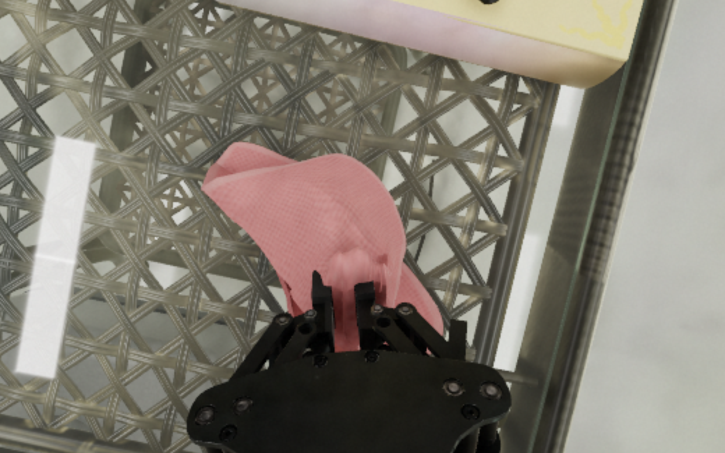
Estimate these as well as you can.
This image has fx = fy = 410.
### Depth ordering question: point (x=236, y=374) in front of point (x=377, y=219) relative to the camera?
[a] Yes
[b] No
a

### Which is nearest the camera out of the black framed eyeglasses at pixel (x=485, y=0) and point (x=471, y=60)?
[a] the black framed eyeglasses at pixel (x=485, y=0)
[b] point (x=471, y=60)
a

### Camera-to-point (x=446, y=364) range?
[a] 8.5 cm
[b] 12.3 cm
b

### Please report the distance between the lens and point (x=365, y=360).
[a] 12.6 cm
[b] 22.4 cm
a

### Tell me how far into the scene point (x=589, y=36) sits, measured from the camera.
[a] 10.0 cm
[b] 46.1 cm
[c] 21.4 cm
c

